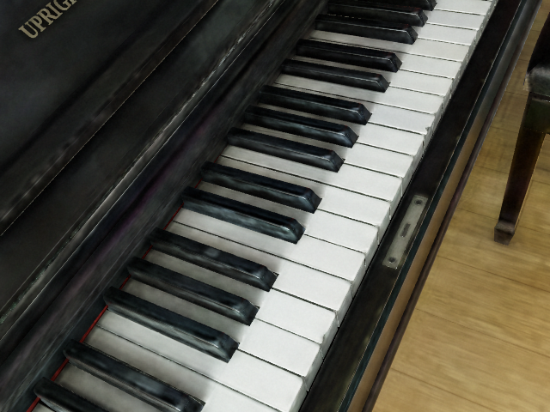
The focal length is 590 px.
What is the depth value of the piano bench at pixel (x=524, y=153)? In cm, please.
about 104.3cm
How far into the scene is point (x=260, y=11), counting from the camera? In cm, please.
about 47.9cm
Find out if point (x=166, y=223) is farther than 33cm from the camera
yes
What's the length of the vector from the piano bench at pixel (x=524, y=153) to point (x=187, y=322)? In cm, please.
about 85.1cm
